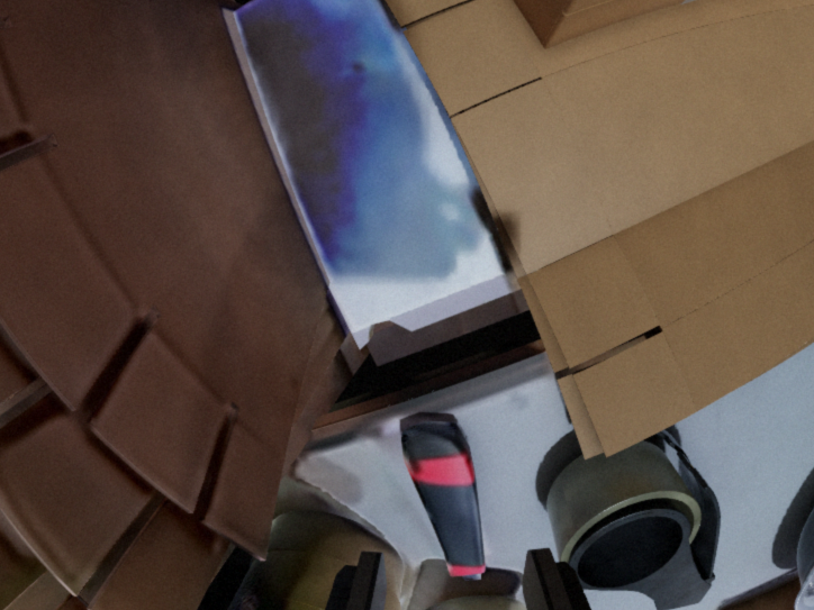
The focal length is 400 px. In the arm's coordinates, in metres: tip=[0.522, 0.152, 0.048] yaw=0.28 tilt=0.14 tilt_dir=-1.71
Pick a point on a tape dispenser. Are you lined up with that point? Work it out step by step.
Tape dispenser: at (599, 512)
Spot straight below the gripper: (459, 403)
Error right in the image ≈ 0.074 m
Error up in the image ≈ -0.038 m
Image right, in the arm's axes = (cos(yaw), sin(yaw)) = (cos(0.28), sin(0.28)) = (0.961, 0.276)
Image up, in the arm's axes = (-sin(yaw), cos(yaw)) = (-0.276, 0.961)
Move = error right × image right + error up × image up = 0.074 × (0.961, 0.276) + (-0.038) × (-0.276, 0.961) = (0.082, -0.016) m
New position = tip + move = (0.522, 0.152) + (0.082, -0.016) = (0.604, 0.136) m
Distance to move = √(0.082² + (-0.016)²) = 0.084 m
Lined up (within 0.02 m)? 0.084 ≥ 0.02, so no
